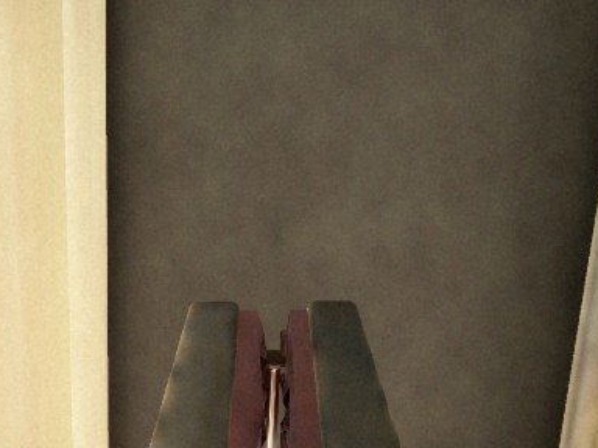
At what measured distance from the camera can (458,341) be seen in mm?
166

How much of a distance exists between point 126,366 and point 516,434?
0.07 metres

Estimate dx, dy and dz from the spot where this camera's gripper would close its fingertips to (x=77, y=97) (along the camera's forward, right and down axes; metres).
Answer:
(0.033, -0.030, -0.036)

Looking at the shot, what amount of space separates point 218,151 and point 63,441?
5.6cm

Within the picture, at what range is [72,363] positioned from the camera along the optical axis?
0.15 meters

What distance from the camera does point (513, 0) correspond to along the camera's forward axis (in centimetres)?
14.8

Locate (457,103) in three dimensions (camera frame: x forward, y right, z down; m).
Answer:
(0.153, 0.025, -0.019)

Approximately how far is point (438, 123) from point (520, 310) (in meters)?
0.04

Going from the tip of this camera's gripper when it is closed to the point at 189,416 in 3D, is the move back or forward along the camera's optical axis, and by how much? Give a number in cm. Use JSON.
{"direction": "back", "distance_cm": 2.8}

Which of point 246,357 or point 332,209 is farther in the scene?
point 332,209

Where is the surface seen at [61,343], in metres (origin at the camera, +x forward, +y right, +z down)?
(0.154, -0.039, 0.019)

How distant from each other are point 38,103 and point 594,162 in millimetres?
89

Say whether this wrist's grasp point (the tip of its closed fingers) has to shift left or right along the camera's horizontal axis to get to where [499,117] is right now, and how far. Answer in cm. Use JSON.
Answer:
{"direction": "right", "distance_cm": 3.5}

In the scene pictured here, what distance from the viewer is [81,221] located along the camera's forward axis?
0.480ft

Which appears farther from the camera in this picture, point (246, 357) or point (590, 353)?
point (590, 353)

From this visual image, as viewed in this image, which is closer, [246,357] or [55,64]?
[246,357]

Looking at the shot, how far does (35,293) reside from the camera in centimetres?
15.5

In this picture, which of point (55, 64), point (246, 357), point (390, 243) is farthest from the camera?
point (390, 243)

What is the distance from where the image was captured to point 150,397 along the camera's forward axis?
0.17m

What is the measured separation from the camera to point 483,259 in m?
0.16

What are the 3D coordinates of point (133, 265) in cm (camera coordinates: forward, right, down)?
(16.0, -2.8, 0.7)

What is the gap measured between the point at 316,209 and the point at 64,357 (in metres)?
0.05

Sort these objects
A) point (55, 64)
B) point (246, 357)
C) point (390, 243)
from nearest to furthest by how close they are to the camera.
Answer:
point (246, 357)
point (55, 64)
point (390, 243)

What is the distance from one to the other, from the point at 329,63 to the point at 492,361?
60 millimetres

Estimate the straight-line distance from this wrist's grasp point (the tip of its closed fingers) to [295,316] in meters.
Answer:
0.009

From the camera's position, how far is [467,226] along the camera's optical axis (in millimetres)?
159

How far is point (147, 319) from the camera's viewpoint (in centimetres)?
16.4
